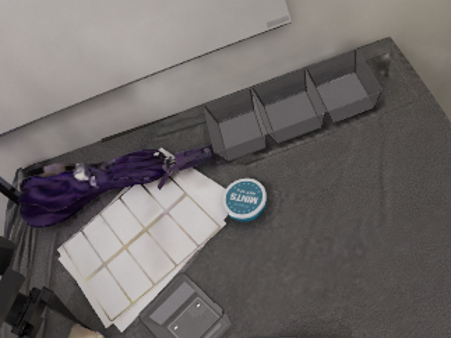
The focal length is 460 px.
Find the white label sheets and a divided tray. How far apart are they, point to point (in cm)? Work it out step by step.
White label sheets: at (106, 263), depth ≈ 80.3 cm
Divided tray: at (275, 99), depth ≈ 89.9 cm
Gap across the image ≈ 44.4 cm
Depth gap = 89.9 - 80.3 = 9.6 cm
Straight-line distance = sqrt(gap across the image^2 + depth gap^2) = sqrt(44.4^2 + 9.6^2) = 45.4 cm
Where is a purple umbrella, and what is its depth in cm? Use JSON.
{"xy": [49, 186], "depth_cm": 87.8}
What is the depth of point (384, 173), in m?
0.713
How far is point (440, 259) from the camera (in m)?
0.586
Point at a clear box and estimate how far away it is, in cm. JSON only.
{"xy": [196, 333], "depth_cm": 65.8}
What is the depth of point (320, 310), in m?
0.614
